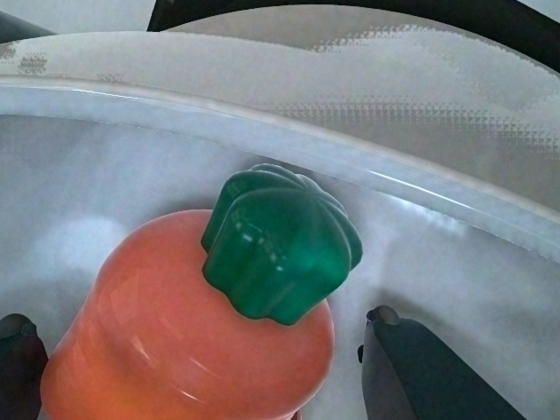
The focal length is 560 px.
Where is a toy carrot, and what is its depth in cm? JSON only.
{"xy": [204, 289], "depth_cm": 6.4}
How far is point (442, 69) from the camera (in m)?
0.04
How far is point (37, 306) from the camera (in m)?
0.10
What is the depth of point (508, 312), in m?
0.08
